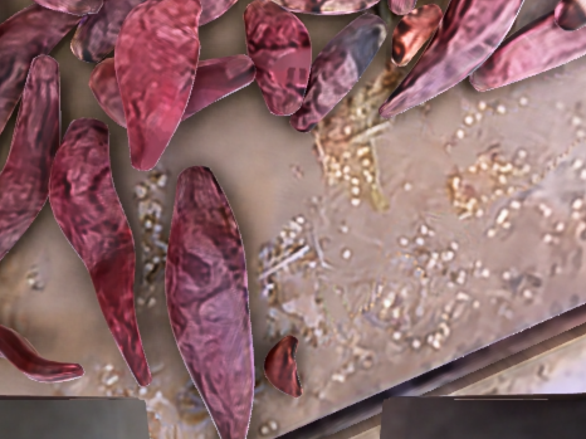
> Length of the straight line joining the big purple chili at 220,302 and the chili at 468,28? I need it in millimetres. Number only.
167
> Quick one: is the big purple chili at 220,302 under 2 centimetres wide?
no
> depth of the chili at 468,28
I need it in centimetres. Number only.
19.1
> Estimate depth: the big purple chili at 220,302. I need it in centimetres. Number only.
18.5
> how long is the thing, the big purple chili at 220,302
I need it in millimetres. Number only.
123
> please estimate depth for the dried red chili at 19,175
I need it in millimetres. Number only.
193
